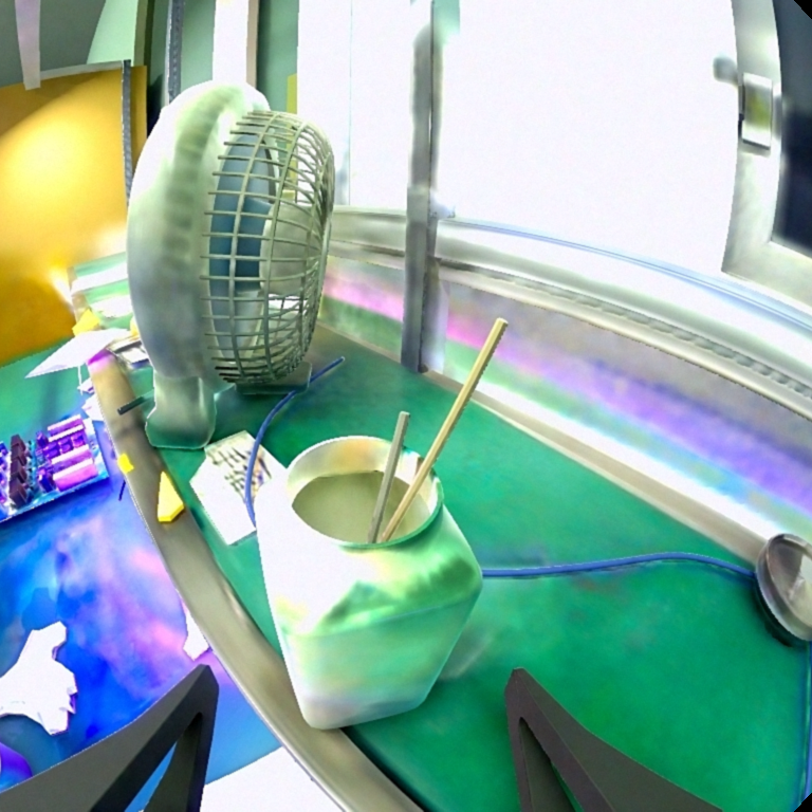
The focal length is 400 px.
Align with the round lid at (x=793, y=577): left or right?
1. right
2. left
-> 1. right
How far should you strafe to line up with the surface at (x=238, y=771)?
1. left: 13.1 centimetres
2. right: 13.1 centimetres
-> 1. left: 13.1 centimetres
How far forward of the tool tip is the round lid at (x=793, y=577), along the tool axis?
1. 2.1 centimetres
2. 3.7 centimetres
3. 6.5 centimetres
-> 1. 2.1 centimetres
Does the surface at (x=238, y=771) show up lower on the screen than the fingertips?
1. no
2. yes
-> 2. yes
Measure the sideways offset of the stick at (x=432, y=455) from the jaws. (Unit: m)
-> right: 0.017 metres
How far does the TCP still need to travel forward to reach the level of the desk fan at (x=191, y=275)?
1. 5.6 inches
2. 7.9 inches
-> 1. 5.6 inches
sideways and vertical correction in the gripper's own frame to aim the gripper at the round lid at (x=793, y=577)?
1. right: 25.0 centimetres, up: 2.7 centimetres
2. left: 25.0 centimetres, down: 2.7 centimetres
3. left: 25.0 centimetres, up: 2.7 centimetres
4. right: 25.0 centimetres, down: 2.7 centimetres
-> 4. right: 25.0 centimetres, down: 2.7 centimetres
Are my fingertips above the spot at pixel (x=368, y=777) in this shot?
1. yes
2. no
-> 1. yes
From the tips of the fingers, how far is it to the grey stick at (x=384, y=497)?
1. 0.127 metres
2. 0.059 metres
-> 2. 0.059 metres
